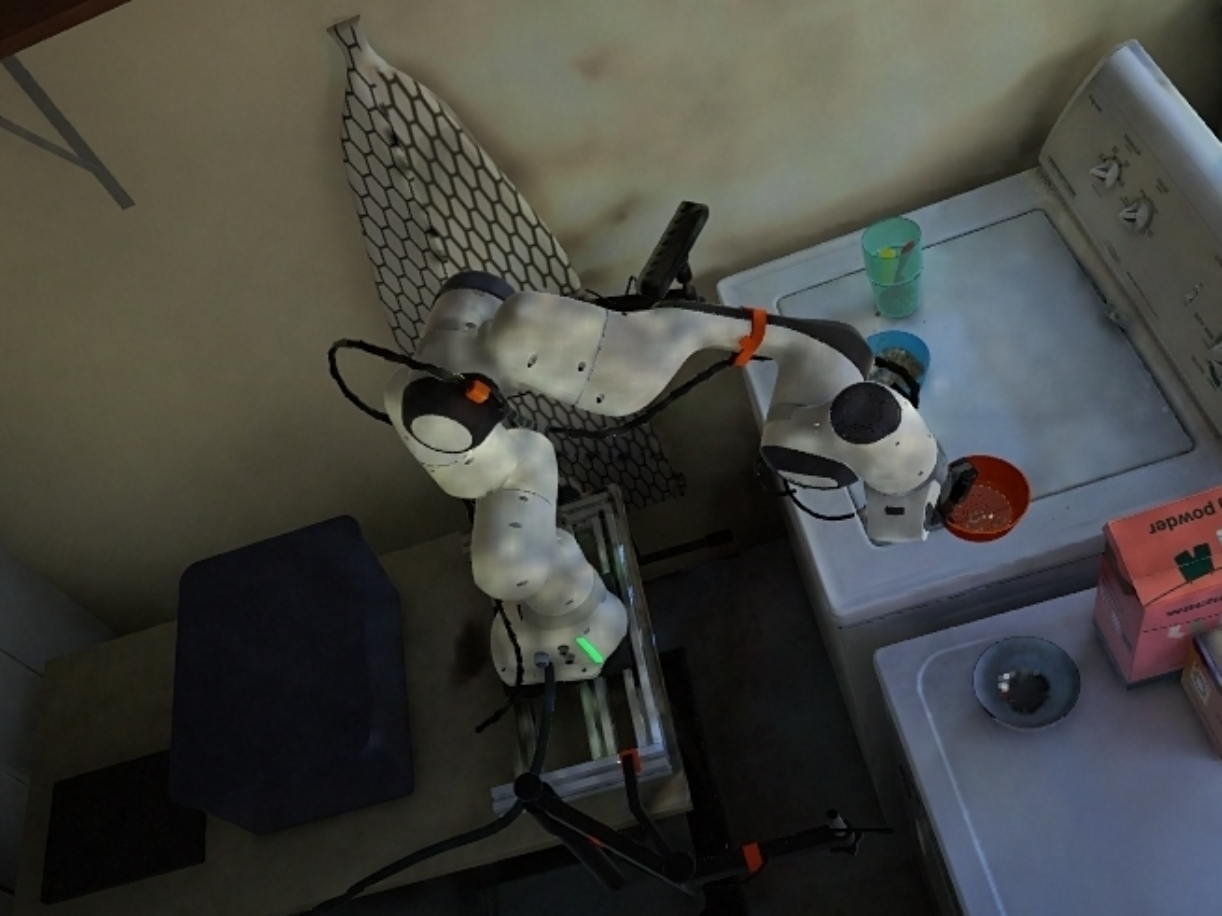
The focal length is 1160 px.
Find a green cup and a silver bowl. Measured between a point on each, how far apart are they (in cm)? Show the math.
Green cup: at (896, 280), depth: about 172.0 cm
Silver bowl: at (1038, 678), depth: about 143.5 cm
Gap across the image: about 56.4 cm
Depth gap = 172.0 - 143.5 = 28.5 cm
Total distance = sqrt(gap across the image^2 + depth gap^2) = sqrt(56.4^2 + 28.5^2) = 63.2 cm
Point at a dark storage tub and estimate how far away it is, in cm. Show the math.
Position in the image: (297, 717)
Edges: (271, 537), (294, 826)
Apparent size = sqrt((294 - 271)^2 + (826 - 537)^2) = 290 px
Real size: about 47.1 cm
Depth = focal length * real size / apparent size = 1160 * 47.1 / 290 = 188.4 cm
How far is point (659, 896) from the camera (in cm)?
237.9
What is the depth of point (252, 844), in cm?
188.4
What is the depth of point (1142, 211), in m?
1.62
